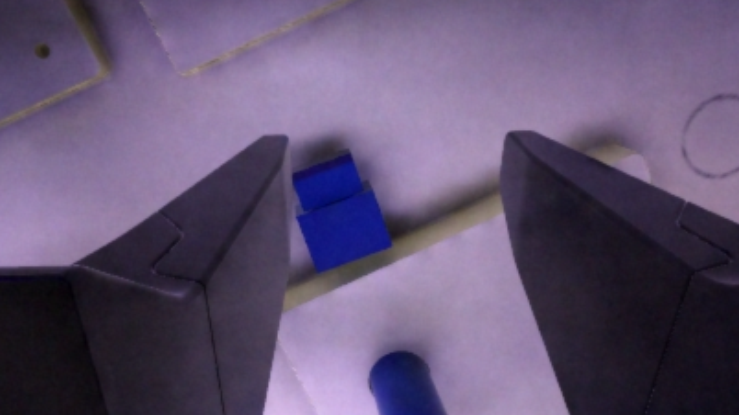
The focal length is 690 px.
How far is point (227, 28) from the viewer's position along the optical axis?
164 millimetres

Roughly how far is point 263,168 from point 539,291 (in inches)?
1.64

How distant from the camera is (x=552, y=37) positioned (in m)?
0.183

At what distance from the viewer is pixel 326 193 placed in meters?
0.176

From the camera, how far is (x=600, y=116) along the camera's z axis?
0.190m

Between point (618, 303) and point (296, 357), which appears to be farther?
point (296, 357)

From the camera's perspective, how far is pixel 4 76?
0.160 m

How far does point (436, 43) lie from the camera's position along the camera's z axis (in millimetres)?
180

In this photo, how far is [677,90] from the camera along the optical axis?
19.1cm

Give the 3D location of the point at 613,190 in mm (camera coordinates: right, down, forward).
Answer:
(29, -2, 83)

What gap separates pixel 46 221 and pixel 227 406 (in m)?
0.129

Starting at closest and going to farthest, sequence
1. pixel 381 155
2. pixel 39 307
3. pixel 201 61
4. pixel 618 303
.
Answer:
pixel 39 307, pixel 618 303, pixel 201 61, pixel 381 155

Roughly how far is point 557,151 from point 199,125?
107mm

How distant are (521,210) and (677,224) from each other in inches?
1.18

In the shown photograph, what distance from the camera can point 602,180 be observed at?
0.086 metres

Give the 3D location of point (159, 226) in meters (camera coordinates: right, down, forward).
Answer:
(-0.022, 0.002, 0.073)

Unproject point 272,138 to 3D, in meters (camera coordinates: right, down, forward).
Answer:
(-0.015, -0.010, 0.105)

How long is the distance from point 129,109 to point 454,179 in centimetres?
8.7

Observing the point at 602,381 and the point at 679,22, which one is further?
the point at 679,22

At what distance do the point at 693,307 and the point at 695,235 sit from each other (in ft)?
0.035

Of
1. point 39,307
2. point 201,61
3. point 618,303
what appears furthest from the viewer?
point 201,61

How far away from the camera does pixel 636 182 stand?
86mm
